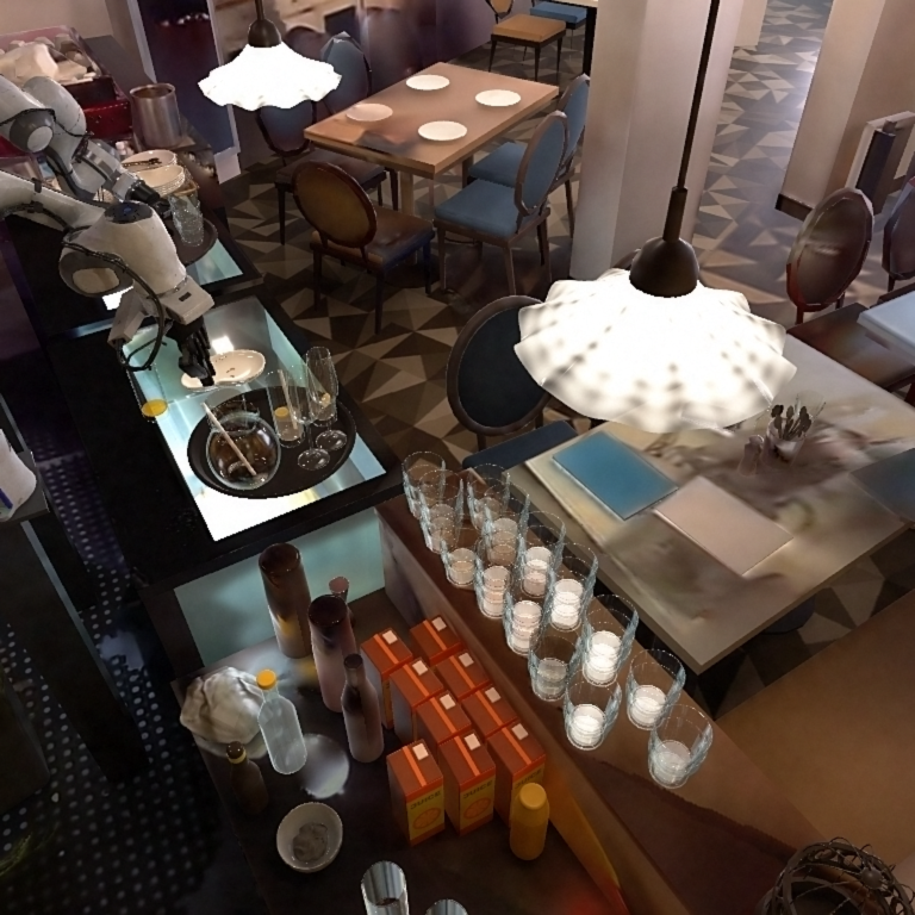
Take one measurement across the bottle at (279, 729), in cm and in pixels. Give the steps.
Actual size ≈ 6.3 cm
Edges: (263, 735), (298, 723)
Size in the image = sqrt((298 - 263)^2 + (735 - 723)^2) = 37 px
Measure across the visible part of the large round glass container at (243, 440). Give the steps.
Actual size ≈ 17.7 cm
Edges: (243, 400), (243, 489)
Size in the image = 489 - 400 = 89 px
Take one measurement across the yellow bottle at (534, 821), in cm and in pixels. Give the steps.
Actual size ≈ 6.0 cm
Edges: (511, 819), (547, 823)
Size in the image = sqrt((547 - 511)^2 + (823 - 819)^2) = 36 px
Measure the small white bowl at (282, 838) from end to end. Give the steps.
Actual size ≈ 11.6 cm
Edges: (287, 813), (333, 860)
Size in the image = sqrt((333 - 287)^2 + (860 - 813)^2) = 66 px
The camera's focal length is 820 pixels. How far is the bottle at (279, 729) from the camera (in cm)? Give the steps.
Depth = focal length * actual size / size in the image = 820 * 6.3 / 37 = 139.6 cm
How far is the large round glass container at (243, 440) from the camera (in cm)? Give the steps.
Depth = focal length * actual size / size in the image = 820 * 17.7 / 89 = 163.1 cm
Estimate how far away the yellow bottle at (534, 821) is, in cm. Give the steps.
Depth = focal length * actual size / size in the image = 820 * 6.0 / 36 = 136.7 cm
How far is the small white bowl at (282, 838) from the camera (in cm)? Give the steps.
Depth = focal length * actual size / size in the image = 820 * 11.6 / 66 = 144.1 cm
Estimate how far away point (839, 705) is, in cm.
213.0
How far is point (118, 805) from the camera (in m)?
2.260
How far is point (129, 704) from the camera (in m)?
2.488
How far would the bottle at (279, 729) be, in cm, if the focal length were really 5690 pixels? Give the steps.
Depth = focal length * actual size / size in the image = 5690 * 6.3 / 37 = 968.8 cm
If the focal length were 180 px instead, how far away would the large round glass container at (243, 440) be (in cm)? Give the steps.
Depth = focal length * actual size / size in the image = 180 * 17.7 / 89 = 35.8 cm
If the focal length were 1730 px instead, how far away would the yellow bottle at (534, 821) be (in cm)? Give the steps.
Depth = focal length * actual size / size in the image = 1730 * 6.0 / 36 = 288.3 cm
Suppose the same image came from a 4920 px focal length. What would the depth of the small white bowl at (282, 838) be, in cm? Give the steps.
Depth = focal length * actual size / size in the image = 4920 * 11.6 / 66 = 864.7 cm
